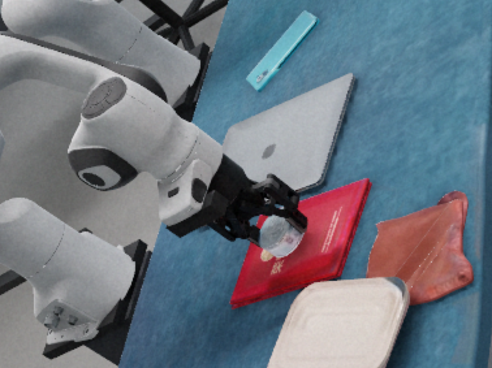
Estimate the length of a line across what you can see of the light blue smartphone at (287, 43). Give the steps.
True size ≈ 16.3 cm
Opposite edges: (252, 86), (312, 15)
Apparent size = √((312 − 252)² + (86 − 15)²) = 93 px
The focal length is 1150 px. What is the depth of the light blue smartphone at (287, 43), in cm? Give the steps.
Depth = focal length × true size / apparent size = 1150 × 16.3 / 93 = 201.6 cm
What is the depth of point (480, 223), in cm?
135.8
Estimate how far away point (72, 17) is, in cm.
210.2
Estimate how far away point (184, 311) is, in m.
1.754
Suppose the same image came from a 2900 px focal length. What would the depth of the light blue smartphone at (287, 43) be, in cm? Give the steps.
Depth = focal length × true size / apparent size = 2900 × 16.3 / 93 = 508.3 cm
